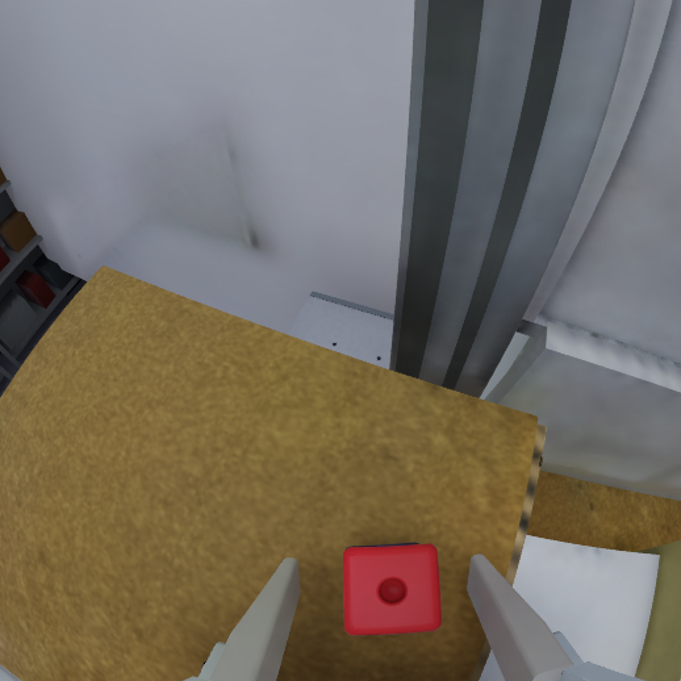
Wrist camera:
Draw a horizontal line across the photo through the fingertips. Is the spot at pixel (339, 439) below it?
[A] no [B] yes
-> A
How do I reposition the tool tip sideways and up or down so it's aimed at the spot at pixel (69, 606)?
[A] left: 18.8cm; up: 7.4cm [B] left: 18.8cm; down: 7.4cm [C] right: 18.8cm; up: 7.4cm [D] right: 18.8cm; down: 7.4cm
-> B
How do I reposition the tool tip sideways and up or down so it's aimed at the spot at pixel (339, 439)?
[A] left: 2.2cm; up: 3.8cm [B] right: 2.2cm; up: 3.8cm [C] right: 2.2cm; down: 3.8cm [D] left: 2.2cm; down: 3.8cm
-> A
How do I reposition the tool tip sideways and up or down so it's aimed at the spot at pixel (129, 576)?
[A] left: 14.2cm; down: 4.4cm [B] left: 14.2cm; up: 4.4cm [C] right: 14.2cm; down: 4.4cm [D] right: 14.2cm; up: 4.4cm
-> A
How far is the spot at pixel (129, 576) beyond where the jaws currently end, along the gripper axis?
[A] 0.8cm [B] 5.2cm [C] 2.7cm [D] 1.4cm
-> C
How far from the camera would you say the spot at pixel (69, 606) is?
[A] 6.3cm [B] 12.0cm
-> B
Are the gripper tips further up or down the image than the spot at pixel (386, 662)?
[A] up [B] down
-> A
